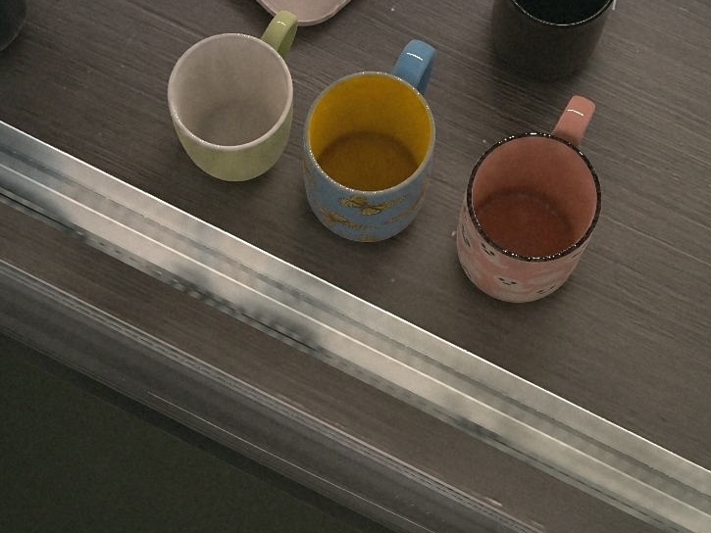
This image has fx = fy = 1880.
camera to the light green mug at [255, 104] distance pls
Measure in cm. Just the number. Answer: 133
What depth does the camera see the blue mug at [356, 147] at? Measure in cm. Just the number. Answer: 133
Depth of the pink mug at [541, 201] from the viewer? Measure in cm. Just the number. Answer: 132
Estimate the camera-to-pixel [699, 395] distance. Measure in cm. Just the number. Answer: 129
